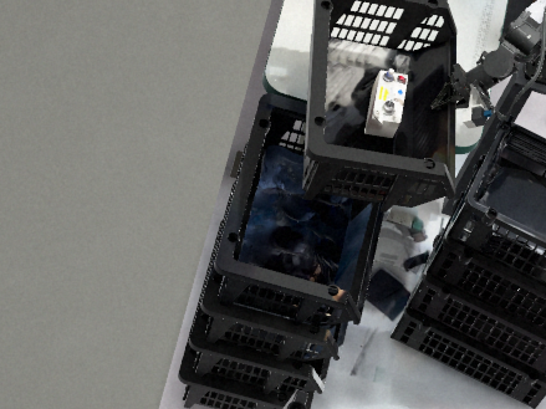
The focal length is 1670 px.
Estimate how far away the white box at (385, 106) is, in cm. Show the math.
Physical size ~ 14.8 cm
Endpoints: (380, 136), (392, 69)
Apparent size = sqrt((392 - 380)**2 + (136 - 69)**2) = 68 px
Distance = focal length * physical size / apparent size = 1670 * 14.8 / 68 = 363.5 cm
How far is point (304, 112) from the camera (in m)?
3.770
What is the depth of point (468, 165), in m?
4.446
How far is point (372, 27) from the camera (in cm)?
395.2
